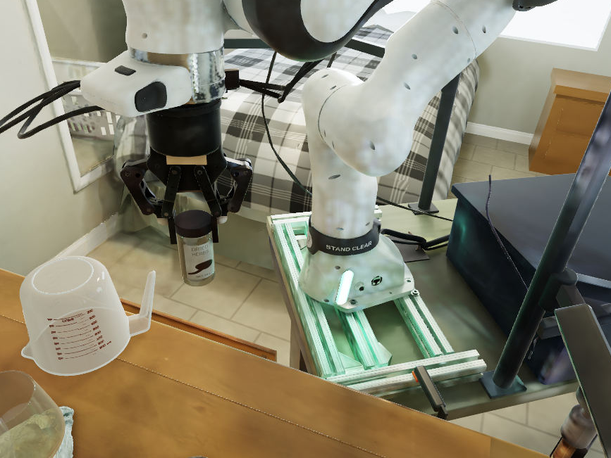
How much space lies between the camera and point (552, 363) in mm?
745

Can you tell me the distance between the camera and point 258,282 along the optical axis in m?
2.121

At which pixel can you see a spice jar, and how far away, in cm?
[200,271], 57.9 cm

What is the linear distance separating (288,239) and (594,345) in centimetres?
71.4

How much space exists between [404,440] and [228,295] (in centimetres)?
152.6

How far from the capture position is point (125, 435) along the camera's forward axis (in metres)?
0.583

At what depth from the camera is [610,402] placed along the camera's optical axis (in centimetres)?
36.0

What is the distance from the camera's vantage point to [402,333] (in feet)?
2.854

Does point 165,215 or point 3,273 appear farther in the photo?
point 3,273

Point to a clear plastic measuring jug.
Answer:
[82, 337]

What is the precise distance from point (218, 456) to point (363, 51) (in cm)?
97.8

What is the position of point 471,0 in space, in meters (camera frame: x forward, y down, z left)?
(0.652, -0.320, -0.232)

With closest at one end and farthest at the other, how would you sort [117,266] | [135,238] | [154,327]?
[154,327]
[117,266]
[135,238]

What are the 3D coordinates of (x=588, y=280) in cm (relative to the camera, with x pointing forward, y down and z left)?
(62.4, 7.0, -38.6)

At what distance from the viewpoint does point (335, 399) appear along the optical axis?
0.635 m

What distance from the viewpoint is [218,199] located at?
0.558 meters

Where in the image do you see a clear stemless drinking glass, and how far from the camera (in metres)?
(27, 431), 0.484 metres

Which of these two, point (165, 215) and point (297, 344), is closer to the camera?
point (165, 215)

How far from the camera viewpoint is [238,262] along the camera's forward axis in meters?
2.232

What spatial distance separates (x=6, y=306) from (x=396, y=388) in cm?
62.1
